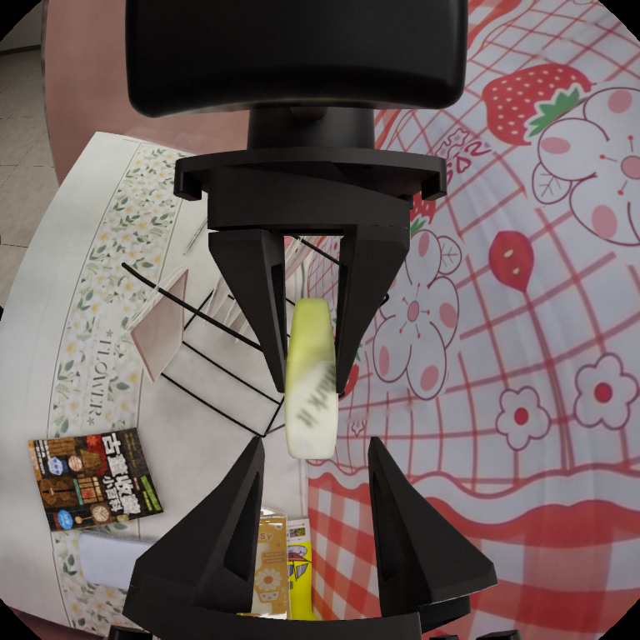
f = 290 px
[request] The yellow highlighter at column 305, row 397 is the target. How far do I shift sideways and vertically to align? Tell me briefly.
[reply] Go 0.5 centimetres left and 0.9 centimetres up.
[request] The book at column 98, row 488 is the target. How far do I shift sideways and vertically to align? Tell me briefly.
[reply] Go 32.2 centimetres left and 25.3 centimetres down.
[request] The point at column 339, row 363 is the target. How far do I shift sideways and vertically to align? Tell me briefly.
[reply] Go 1.0 centimetres right and 2.9 centimetres up.
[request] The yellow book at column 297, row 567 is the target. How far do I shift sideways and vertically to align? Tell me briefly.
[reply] Go 3.6 centimetres left and 43.9 centimetres down.
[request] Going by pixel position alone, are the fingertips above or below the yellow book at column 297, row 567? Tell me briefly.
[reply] The fingertips appear above the yellow book at column 297, row 567 in the image.
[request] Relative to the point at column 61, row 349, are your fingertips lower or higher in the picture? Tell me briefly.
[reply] In the picture, the fingertips appear lower than the point at column 61, row 349.
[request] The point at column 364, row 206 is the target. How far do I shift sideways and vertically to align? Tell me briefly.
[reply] Go 1.7 centimetres right and 9.4 centimetres up.
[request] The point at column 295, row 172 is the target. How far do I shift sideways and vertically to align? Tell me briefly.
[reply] Go 0.7 centimetres left and 10.5 centimetres up.
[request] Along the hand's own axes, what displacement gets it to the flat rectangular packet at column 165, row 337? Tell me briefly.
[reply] Shift 17.5 centimetres left, 6.5 centimetres down and 17.4 centimetres forward.
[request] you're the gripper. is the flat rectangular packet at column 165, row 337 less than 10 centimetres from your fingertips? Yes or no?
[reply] no
